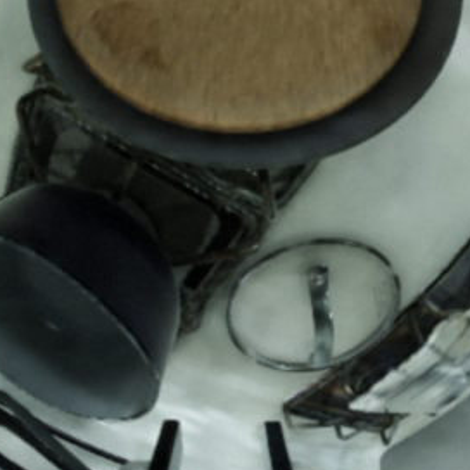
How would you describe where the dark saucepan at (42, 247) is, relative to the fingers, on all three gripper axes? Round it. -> 3 inches to the left; 3 inches up; 0 inches forward
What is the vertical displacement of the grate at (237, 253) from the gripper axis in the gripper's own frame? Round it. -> 3 inches up
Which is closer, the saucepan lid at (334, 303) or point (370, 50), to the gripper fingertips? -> The saucepan lid at (334, 303)
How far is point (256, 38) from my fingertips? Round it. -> 7 inches
